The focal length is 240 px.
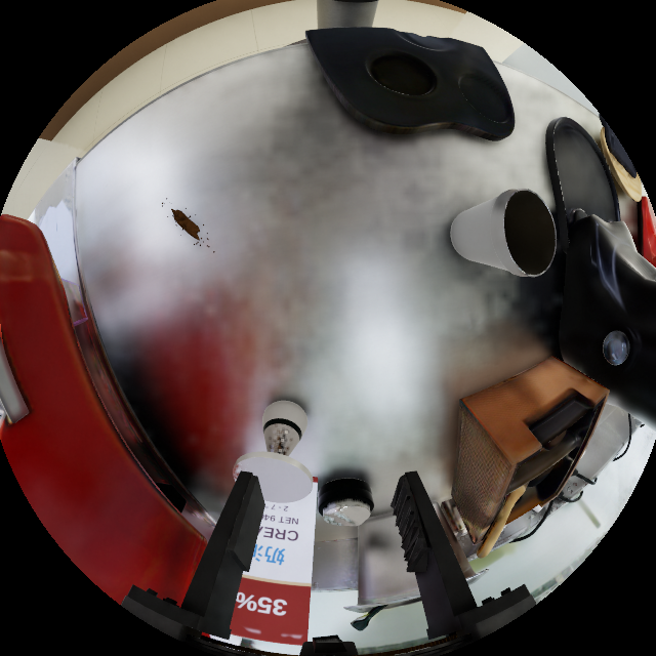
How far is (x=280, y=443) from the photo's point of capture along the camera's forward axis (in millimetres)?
170

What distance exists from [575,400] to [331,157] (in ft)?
1.07

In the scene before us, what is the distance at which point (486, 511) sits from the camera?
0.16m

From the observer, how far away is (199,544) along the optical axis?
0.20 m

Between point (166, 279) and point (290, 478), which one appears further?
point (166, 279)

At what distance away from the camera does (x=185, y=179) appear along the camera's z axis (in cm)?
15.5

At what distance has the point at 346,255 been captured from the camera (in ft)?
0.59

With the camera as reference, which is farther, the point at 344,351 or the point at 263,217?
the point at 344,351

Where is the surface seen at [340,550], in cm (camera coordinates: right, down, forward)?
(2.3, 39.1, 28.9)

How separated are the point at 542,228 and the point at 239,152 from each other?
0.24 meters

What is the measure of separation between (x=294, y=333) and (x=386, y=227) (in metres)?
0.12

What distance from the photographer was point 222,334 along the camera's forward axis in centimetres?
19.6

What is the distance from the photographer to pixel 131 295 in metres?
0.18

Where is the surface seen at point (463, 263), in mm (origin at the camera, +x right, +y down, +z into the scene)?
(119, -56, 180)

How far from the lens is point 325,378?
0.687ft

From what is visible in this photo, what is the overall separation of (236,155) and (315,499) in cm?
34.3
